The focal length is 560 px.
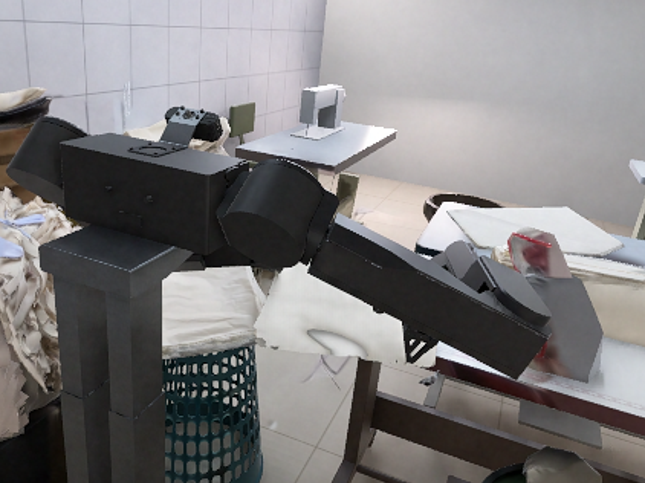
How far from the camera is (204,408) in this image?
2.00 m

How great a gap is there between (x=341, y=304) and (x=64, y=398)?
655 millimetres

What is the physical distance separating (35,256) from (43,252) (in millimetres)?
596

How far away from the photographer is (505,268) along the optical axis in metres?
0.88

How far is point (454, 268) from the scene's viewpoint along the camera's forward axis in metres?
0.96

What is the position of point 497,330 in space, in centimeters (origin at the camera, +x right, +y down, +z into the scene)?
(23.2, 11.9, 75.0)

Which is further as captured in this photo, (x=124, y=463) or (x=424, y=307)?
(x=124, y=463)

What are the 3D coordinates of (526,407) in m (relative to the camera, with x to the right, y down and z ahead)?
(0.769, 0.625, 2.134)

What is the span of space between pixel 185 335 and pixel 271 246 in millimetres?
737

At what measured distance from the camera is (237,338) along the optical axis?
1.42 meters

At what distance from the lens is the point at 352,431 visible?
5.557ft

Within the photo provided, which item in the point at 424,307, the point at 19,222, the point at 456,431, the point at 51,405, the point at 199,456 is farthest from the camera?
the point at 456,431

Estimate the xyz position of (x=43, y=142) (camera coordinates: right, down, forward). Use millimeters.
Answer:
(-434, -153, 848)

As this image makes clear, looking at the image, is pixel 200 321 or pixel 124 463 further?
pixel 200 321

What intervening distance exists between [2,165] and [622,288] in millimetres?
2025

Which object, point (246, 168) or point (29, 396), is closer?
point (246, 168)

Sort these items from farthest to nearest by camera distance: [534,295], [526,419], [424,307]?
[526,419], [534,295], [424,307]

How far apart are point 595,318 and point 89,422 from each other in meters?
1.03

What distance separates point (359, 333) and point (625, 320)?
66.5 cm

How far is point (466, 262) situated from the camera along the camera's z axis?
954 millimetres

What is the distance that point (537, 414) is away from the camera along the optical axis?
2099mm

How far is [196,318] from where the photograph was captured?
1.47m

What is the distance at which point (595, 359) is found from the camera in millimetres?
1192
